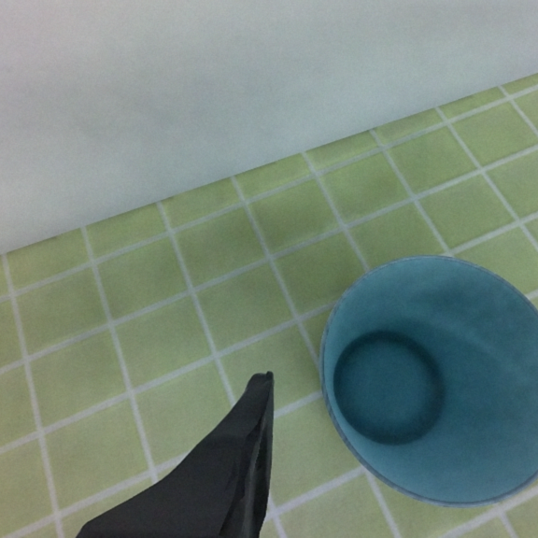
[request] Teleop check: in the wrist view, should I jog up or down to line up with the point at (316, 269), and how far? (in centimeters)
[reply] up 0.9
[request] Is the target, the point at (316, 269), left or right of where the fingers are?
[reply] left
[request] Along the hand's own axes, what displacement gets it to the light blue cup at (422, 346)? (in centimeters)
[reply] right 1.9, down 2.2, forward 8.0
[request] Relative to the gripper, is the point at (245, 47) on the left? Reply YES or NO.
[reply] YES
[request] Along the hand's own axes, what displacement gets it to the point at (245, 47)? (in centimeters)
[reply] left 6.8, up 11.5, forward 8.3
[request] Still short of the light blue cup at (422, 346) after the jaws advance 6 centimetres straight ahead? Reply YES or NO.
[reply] YES
